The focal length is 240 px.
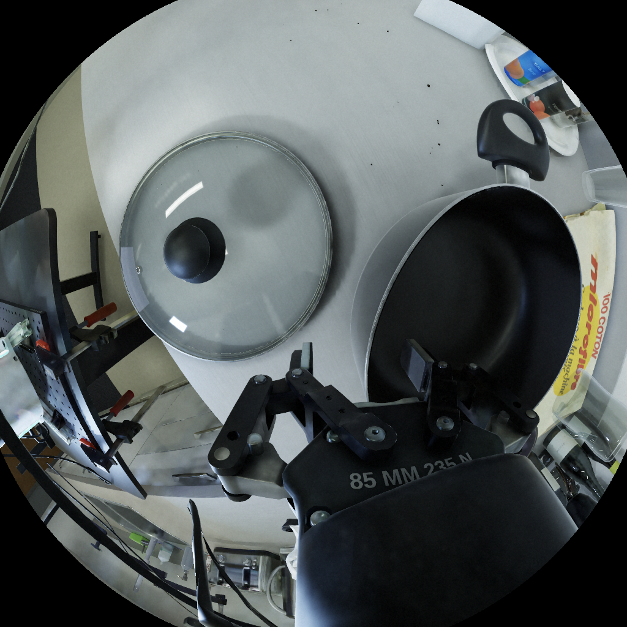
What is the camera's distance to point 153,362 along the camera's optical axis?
1.326m

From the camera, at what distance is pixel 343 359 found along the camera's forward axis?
0.259m

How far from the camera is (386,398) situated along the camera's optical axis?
23.7 cm

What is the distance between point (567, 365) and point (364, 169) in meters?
0.539

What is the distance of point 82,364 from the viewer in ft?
0.938

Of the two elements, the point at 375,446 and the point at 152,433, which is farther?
the point at 152,433

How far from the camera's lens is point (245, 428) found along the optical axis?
7.8 centimetres

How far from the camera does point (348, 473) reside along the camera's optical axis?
60 millimetres

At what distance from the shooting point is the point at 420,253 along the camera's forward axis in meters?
0.216

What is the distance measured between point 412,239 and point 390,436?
10.2cm

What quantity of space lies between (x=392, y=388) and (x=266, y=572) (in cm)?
84.7

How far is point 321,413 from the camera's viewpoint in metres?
0.083

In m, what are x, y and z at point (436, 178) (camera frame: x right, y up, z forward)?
(0.128, 0.141, 0.195)

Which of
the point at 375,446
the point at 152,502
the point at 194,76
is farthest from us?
the point at 152,502

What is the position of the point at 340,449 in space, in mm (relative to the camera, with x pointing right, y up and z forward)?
(9, -46, 70)

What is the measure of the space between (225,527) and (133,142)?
869mm

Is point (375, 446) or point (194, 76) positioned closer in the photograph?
point (375, 446)
